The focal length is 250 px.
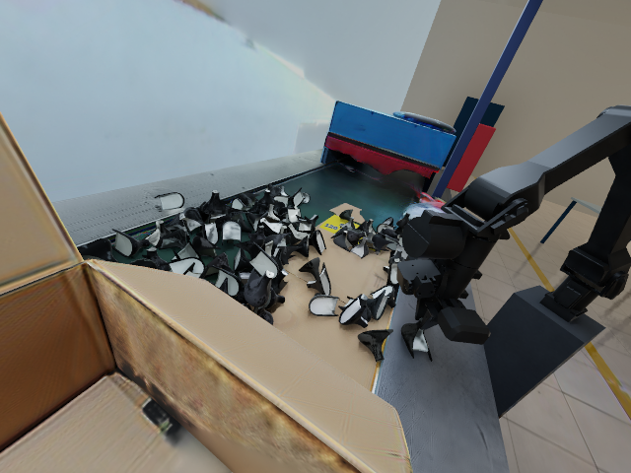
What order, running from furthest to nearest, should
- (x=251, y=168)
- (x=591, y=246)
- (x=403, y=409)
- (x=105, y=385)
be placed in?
(x=251, y=168)
(x=591, y=246)
(x=403, y=409)
(x=105, y=385)

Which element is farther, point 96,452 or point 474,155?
point 474,155

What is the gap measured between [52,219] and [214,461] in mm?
253

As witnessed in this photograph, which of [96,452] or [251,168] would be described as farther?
[251,168]

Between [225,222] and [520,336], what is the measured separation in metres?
0.741

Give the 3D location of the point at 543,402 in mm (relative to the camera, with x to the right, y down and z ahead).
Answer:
(1307, 944, 1412)

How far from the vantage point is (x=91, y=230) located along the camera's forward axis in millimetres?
542

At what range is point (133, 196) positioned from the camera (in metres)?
0.693

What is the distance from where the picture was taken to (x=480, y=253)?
1.154 ft

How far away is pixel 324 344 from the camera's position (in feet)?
1.482

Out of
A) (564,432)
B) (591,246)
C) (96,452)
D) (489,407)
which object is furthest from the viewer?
(564,432)

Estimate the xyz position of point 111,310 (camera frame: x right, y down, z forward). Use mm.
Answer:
(-177, 64, 227)

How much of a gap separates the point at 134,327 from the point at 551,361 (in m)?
0.743

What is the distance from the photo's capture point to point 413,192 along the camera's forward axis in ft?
5.063

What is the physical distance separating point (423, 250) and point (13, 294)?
0.380 meters

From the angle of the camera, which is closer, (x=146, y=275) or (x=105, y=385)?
(x=146, y=275)

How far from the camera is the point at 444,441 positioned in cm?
34.5

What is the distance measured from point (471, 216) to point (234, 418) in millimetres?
343

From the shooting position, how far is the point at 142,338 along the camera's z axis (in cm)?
21.7

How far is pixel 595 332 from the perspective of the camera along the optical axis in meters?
0.517

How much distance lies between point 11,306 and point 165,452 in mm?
178

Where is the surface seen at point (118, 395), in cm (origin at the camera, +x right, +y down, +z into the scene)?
(-20.1, 16.2, 26.6)

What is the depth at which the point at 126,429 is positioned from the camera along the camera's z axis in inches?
9.72
